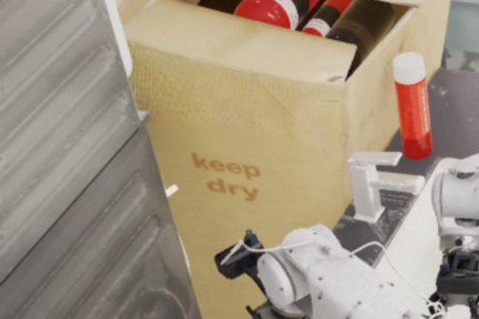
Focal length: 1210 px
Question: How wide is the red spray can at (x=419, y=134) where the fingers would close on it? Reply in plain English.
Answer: My estimate is 0.06 metres.

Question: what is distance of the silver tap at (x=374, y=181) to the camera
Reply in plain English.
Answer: It's roughly 2.22 metres from the lens.

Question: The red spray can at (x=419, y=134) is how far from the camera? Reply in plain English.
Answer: It's roughly 2.38 metres from the lens.

